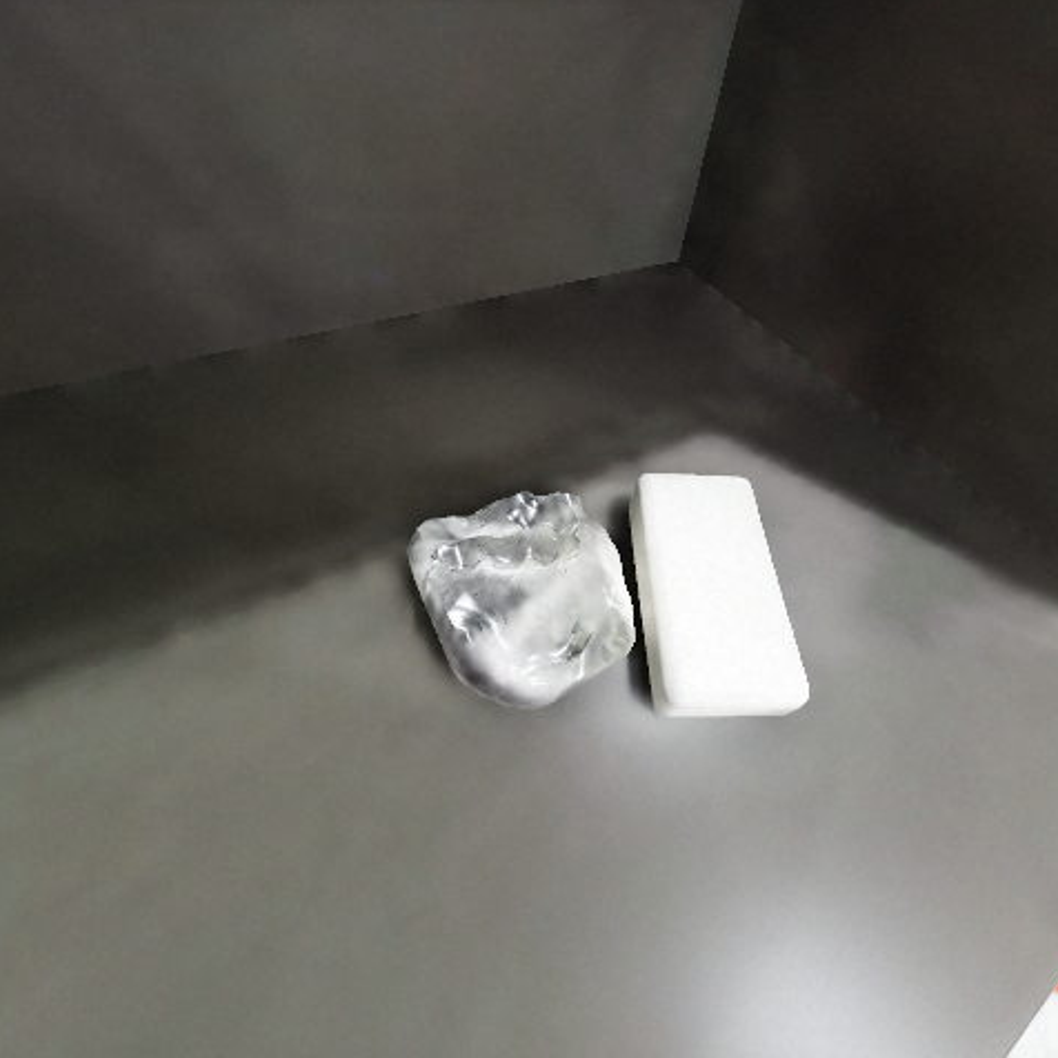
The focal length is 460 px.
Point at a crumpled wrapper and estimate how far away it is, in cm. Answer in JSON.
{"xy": [547, 596], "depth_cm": 7.6}
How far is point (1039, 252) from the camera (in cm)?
9.7
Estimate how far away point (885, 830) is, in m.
0.07
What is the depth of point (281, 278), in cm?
12.4
